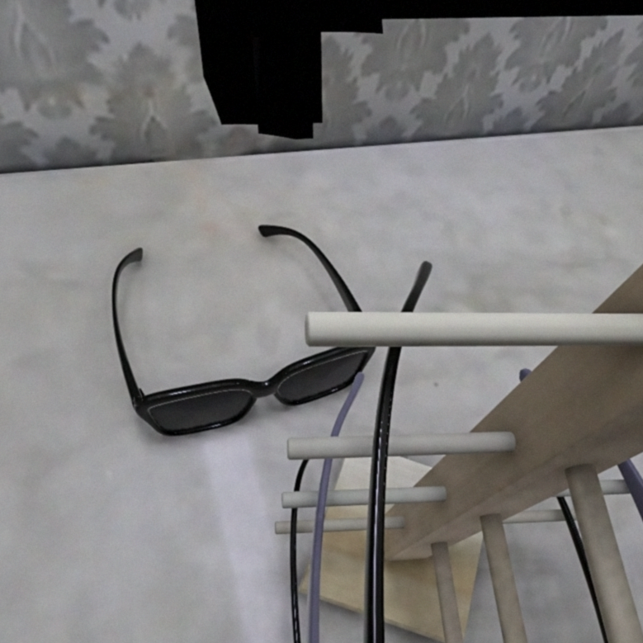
**Need the camera-distance difference: the wooden display rack at (551, 421) minus the black framed clear glasses at (372, 640). Reply in plain English.**
Roughly 0.052 m farther from the camera.

**What's the z-distance of the spot at pixel (275, 177) from the camera? Reply in plain English.**
Looks like 0.466 m.

**How much is the distance from the black framed clear glasses at (372, 640) to the wooden display rack at (551, 421)? Reply in plain English.**
The distance is about 0.076 m.

**How far does the camera sit from the black sunglasses at (315, 376)? Reply in plain English.**
Estimated at 0.336 m.

**Now find how far the spot at pixel (286, 219) is from the black sunglasses at (315, 376). Reply in plain English.**
The distance is about 0.160 m.

**What's the camera depth reading for the spot at pixel (248, 1)? Reply in plain English.**
The camera is 0.019 m from the spot at pixel (248, 1).

**Range to the spot at pixel (73, 145)? Reply in plain English.**
Somewhere near 0.452 m.

**Estimate how far from the lens the spot at pixel (595, 94) is. Reply in plain English.**
Looks like 0.556 m.

